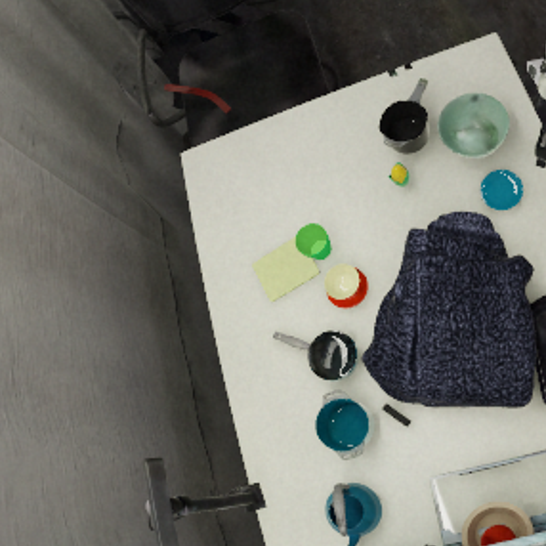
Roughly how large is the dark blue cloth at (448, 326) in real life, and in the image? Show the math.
Real size ≈ 41.7 cm
Opposite edges: (448, 214), (448, 406)
Size in the image = 406 − 214 = 192 px
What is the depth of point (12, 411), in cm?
105.9
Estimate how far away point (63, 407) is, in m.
1.22
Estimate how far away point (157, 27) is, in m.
2.17
